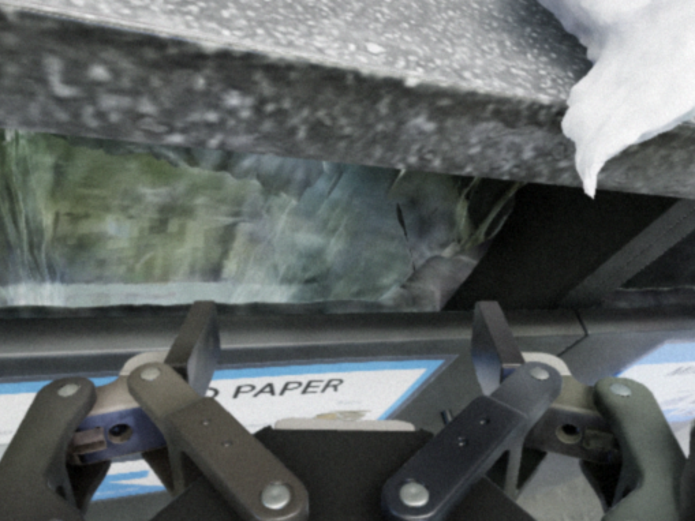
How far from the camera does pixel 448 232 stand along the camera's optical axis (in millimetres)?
489

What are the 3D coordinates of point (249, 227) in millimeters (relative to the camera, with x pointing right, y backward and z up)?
(-143, -841, 49)

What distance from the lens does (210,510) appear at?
0.113 meters

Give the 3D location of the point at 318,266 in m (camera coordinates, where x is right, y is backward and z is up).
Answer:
(-0.033, -0.657, -0.007)

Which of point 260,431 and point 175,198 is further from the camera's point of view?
point 175,198

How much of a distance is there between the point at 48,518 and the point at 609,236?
0.328m

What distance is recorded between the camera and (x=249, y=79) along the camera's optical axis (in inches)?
5.57

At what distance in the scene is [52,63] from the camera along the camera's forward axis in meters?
0.126

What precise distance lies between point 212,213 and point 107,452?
682mm

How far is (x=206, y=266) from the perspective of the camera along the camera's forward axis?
0.902m

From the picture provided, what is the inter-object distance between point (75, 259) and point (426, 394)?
0.603 metres

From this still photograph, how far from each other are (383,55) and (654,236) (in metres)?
0.254

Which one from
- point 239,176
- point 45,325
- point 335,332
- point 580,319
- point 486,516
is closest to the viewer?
point 486,516

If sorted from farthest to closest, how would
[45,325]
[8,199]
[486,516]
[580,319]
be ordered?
[8,199] → [580,319] → [45,325] → [486,516]

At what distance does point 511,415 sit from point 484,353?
0.051 meters

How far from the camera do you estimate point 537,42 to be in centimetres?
19.2

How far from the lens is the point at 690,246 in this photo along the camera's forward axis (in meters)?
0.706

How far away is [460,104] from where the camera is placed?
16.4 centimetres

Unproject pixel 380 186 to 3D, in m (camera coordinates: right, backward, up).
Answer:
(0.031, -0.552, 0.071)

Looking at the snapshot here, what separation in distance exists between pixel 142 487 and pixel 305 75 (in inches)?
15.63

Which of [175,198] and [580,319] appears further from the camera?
[175,198]

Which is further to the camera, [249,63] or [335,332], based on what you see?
[335,332]

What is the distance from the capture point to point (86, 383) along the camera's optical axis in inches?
5.71
